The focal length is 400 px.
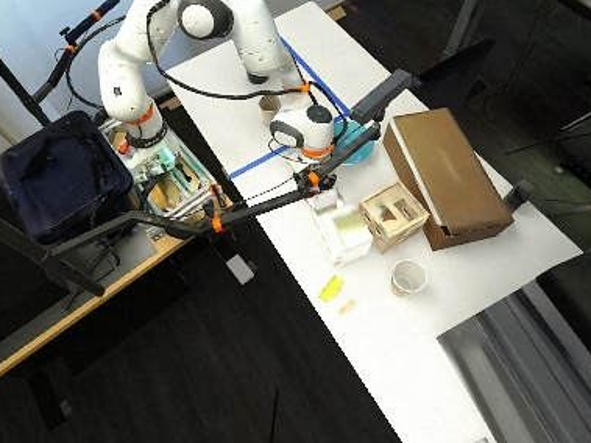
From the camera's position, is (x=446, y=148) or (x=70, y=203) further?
(x=446, y=148)

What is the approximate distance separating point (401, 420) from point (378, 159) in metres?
0.79

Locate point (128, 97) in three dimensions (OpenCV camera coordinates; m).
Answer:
(-0.415, -0.310, 0.958)

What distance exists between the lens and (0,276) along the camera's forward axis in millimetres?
1071

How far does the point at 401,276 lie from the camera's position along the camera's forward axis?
4.112ft

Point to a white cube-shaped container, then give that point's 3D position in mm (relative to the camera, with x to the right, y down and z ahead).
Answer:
(332, 212), at (108, -29, 1204)

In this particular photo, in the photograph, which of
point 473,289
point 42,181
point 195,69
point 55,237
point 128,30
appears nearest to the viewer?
point 128,30

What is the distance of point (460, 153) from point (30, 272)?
130.7 cm

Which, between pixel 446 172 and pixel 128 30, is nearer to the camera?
pixel 128 30

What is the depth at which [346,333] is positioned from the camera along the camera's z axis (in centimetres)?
119.4

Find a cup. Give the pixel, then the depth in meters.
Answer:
(412, 270), 1.198 meters

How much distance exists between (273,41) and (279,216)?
585mm

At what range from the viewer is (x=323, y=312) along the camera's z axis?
3.994ft

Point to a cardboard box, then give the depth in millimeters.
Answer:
(448,186), 1223 millimeters

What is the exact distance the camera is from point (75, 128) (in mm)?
1201

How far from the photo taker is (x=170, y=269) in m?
1.87

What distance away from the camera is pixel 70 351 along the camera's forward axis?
1.71 m

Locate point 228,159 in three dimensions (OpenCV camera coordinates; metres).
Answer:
(-0.245, -0.227, 1.445)

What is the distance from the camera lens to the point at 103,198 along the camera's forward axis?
1.07 metres

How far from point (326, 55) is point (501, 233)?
36.91 inches
